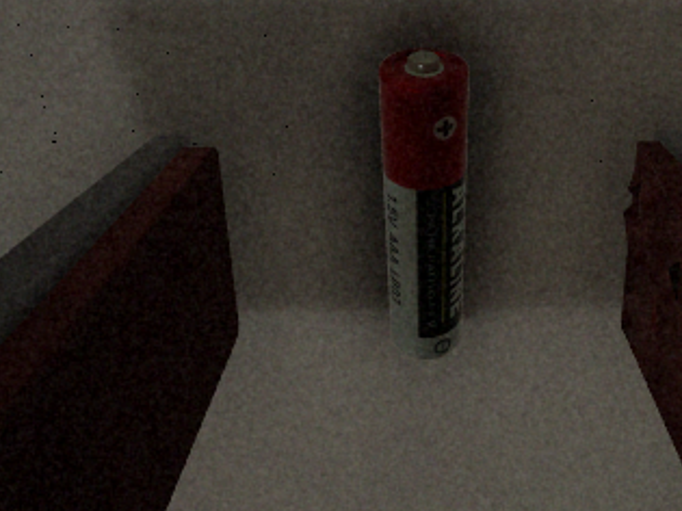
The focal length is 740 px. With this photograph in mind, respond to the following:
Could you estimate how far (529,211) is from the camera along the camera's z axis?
10.0 centimetres

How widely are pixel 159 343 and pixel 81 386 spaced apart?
0.013 meters

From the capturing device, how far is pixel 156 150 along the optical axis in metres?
0.071

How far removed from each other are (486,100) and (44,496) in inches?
2.54

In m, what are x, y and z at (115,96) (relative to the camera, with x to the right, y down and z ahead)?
(-0.026, -0.019, 0.093)

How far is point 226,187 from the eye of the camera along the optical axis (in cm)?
10.1

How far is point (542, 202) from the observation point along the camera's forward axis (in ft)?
0.323

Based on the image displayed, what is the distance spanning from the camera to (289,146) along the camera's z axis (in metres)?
0.096

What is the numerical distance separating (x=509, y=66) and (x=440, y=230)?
0.071 ft

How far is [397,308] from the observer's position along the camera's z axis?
101mm

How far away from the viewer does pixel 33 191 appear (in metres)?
0.103

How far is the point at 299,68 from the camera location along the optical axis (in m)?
0.088

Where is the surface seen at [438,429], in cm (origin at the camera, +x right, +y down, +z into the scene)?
(1.7, 3.0, 13.2)

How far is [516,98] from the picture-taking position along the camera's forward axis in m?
0.088

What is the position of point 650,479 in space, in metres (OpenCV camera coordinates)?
(0.059, 0.043, 0.140)

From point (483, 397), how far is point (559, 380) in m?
0.013
